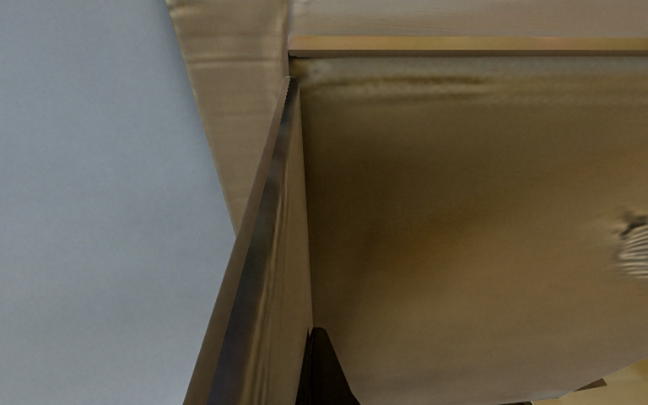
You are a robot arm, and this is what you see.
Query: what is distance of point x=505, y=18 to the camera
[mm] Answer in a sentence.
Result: From the viewpoint of this photo, point x=505, y=18 is 70 mm away.
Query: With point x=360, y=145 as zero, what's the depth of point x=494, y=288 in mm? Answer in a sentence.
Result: Seen from the camera, point x=494, y=288 lies further off than point x=360, y=145 by about 55 mm.
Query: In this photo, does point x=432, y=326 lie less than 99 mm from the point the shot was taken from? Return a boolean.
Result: False
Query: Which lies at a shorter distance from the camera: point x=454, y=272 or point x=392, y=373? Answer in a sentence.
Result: From the camera's viewpoint, the closer of point x=454, y=272 and point x=392, y=373 is point x=454, y=272.
